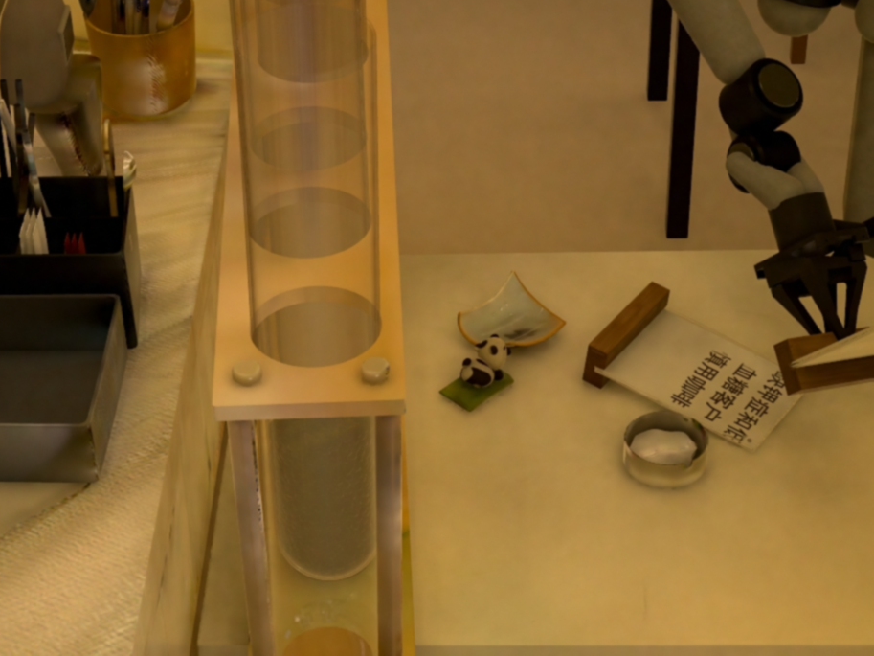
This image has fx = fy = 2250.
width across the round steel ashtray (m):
0.08
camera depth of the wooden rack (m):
1.66
